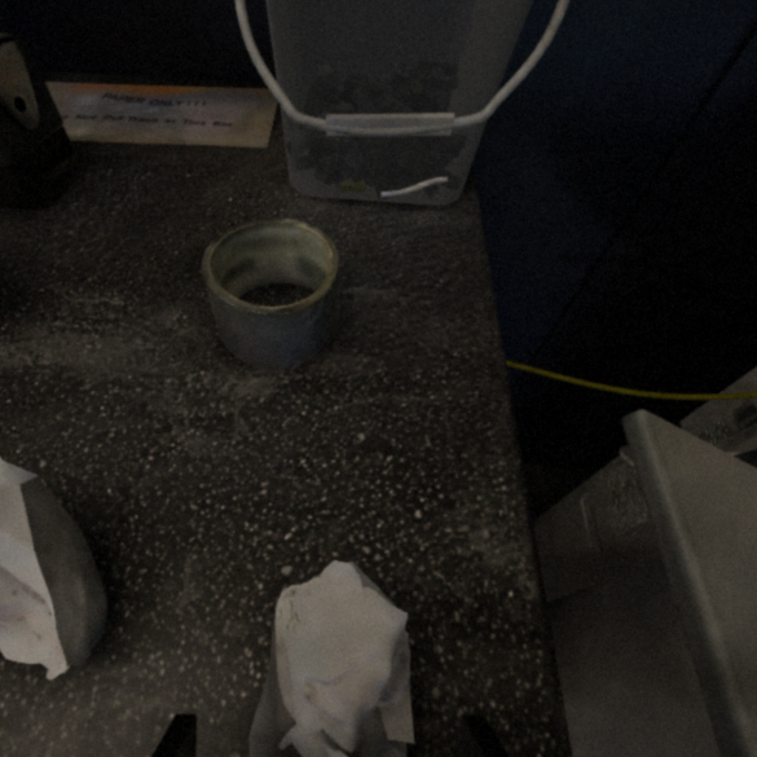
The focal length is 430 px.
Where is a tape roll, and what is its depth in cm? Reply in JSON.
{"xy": [287, 338], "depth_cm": 25.2}
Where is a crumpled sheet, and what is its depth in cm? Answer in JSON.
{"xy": [352, 717], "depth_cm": 14.0}
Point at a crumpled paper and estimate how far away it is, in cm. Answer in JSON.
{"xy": [40, 555], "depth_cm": 15.5}
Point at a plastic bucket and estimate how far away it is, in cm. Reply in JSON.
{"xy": [379, 113], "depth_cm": 30.9}
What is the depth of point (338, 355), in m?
0.28
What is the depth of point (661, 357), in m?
0.80
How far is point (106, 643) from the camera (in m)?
0.19
